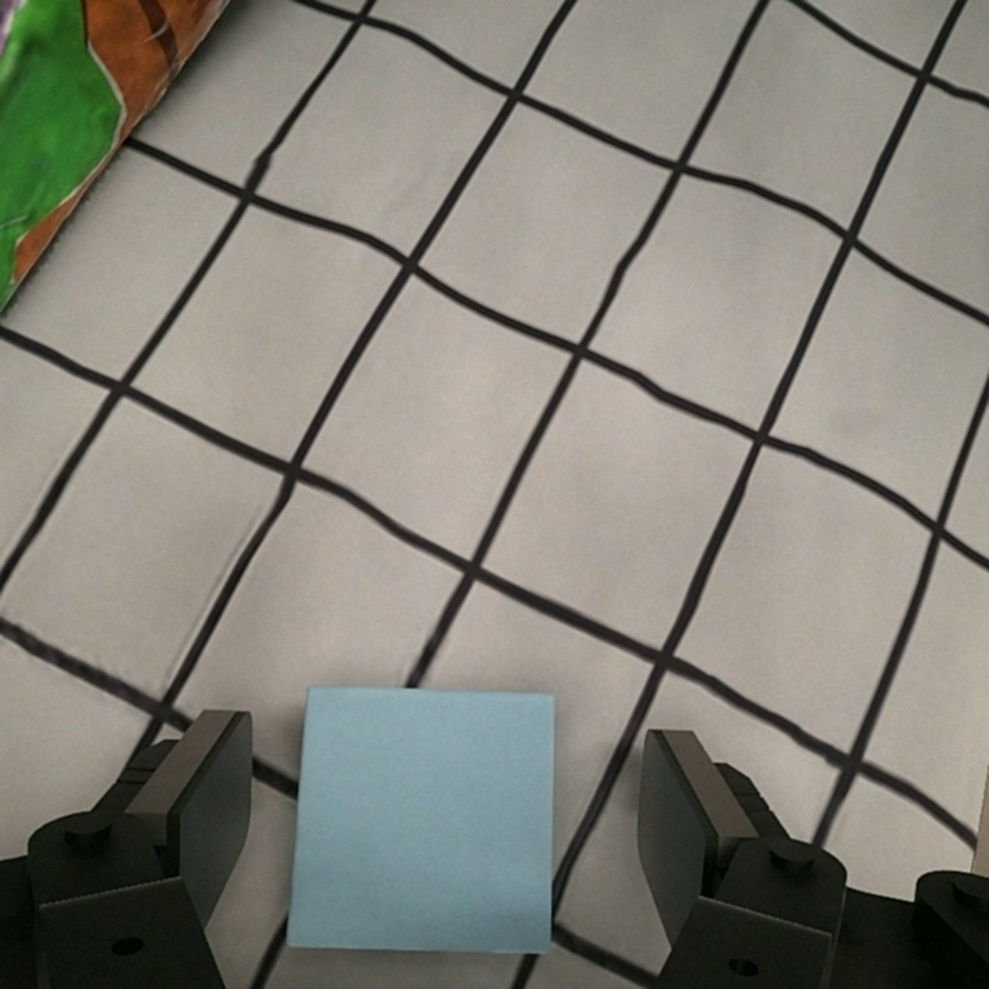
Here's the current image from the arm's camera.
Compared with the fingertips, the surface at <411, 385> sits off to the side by 7 millimetres to the left.
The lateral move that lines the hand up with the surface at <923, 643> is 87 millimetres to the right.
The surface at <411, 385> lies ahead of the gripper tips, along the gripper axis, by 40 millimetres.
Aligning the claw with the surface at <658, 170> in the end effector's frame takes 44 millimetres to the right and 105 millimetres up.
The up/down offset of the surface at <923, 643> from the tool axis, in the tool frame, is 14 millimetres up.
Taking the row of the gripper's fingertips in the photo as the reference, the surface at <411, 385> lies above it.
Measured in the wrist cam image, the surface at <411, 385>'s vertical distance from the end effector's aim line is 61 millimetres up.
